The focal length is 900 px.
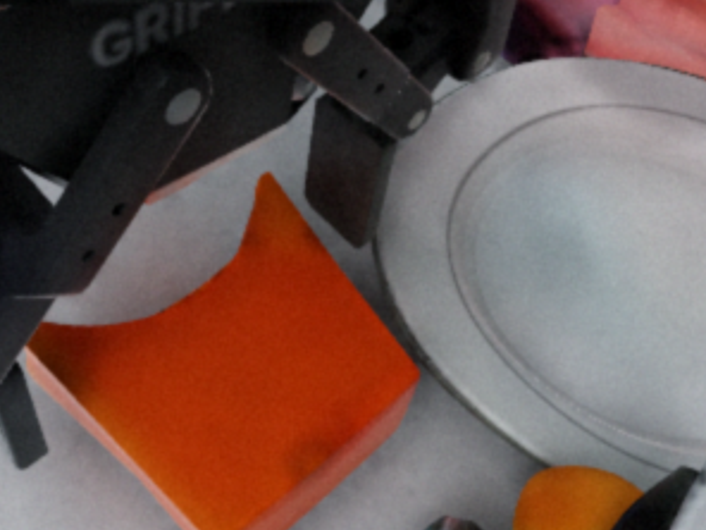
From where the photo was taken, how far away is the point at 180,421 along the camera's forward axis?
0.191m

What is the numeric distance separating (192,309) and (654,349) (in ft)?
0.417

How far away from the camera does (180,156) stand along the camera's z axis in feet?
0.471

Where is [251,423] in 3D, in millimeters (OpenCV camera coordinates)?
(-22, 34, 196)

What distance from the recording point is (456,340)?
0.227 metres

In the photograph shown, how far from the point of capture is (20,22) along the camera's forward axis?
10.4 cm

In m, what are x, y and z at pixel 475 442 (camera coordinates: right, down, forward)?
(0.030, 0.045, 0.231)

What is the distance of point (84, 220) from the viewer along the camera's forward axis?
4.97 inches

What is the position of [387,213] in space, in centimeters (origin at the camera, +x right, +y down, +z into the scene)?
(0.9, -1.4, 24.8)

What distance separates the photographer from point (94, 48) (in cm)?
11.4

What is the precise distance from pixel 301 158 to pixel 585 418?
11.7 centimetres

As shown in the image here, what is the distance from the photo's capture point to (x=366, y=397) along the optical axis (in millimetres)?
206

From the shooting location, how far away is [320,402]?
0.664ft

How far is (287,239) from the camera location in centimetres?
21.9
